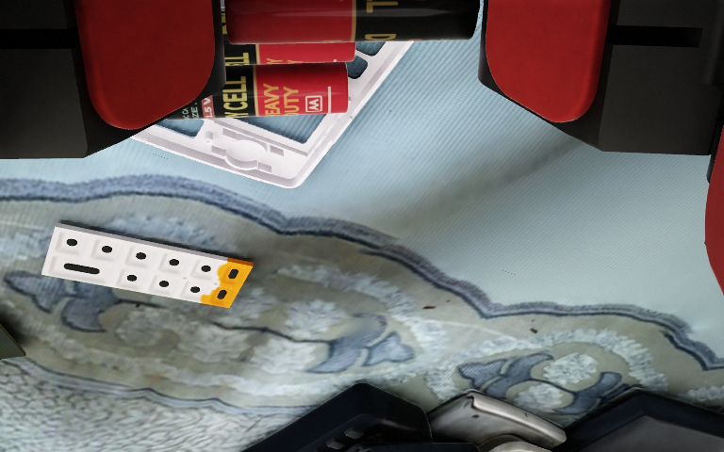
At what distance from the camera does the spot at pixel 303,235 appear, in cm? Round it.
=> 27 centimeters.
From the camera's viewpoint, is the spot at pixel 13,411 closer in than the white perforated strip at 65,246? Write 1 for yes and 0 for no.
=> 0
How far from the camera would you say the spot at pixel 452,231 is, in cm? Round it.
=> 28 centimeters.
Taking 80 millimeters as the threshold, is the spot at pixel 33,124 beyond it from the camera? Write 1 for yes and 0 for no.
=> 1
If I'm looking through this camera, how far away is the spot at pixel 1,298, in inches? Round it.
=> 11 inches.
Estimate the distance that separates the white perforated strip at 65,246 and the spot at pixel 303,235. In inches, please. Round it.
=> 3 inches.
